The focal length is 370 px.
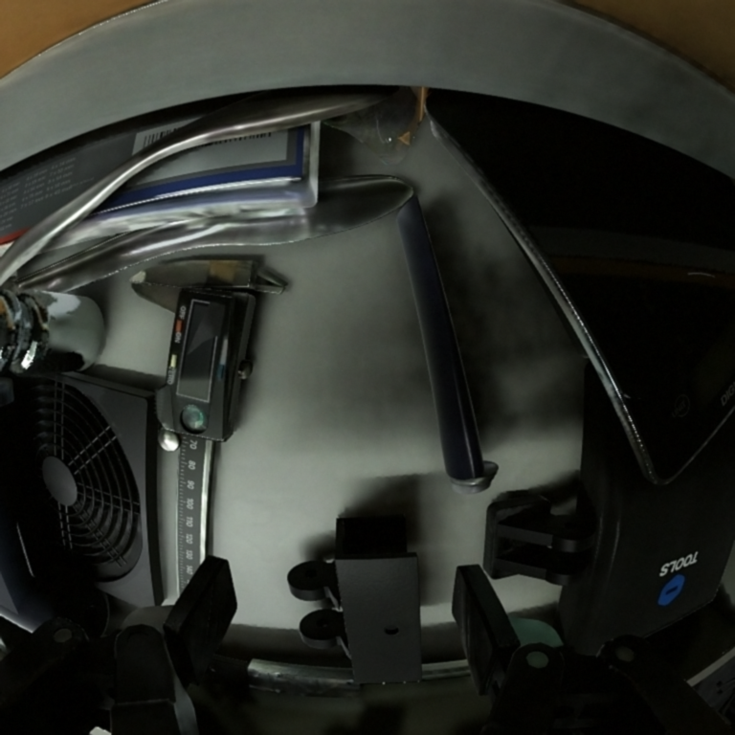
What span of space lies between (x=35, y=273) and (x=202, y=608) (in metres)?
0.194

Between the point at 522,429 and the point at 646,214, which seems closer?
the point at 646,214

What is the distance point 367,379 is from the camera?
0.508 ft

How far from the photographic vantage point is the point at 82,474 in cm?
14.2

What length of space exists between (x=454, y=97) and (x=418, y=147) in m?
0.034

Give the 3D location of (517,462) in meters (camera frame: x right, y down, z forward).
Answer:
(0.071, 0.045, 0.160)

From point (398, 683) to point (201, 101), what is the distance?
303mm

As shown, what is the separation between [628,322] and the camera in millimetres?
113

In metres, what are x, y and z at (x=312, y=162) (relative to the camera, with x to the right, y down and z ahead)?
(-0.020, -0.076, 0.121)

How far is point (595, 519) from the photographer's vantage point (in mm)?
138

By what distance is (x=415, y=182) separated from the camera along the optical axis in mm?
150

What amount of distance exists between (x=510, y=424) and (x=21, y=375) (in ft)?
0.722

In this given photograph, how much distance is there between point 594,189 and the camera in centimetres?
11.4

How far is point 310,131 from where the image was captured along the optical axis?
114 mm

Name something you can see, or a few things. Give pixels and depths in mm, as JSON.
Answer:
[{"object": "digital caliper", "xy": [221, 320], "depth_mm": 136}, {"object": "silver cylinder", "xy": [60, 344], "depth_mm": 117}]

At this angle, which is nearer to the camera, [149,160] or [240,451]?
[149,160]

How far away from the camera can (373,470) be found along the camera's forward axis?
0.158 metres

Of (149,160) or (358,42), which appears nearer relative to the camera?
(358,42)
